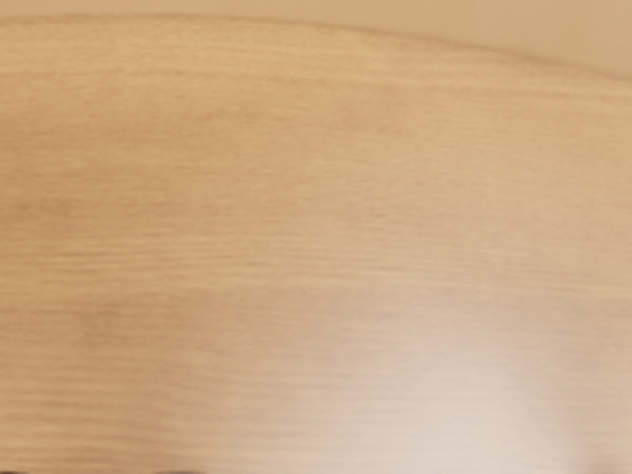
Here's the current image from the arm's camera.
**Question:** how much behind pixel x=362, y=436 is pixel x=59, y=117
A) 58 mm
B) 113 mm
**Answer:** A

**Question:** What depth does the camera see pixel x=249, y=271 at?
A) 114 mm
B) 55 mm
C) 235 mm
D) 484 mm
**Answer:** C

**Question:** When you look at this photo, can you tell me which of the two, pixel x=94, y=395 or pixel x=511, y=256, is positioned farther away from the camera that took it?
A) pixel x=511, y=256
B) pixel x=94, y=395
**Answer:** A

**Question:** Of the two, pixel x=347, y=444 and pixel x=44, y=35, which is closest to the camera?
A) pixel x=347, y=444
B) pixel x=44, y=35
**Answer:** A

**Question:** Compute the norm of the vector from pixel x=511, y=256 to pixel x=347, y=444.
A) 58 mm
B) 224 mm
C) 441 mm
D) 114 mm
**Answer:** D

